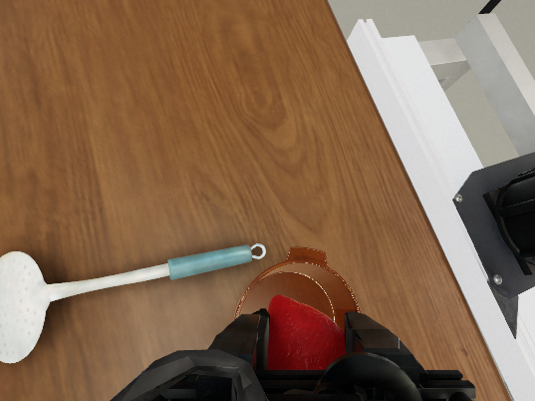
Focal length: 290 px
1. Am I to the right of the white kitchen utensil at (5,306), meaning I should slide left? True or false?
true
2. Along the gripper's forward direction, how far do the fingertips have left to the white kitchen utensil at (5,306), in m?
It's 0.023m.
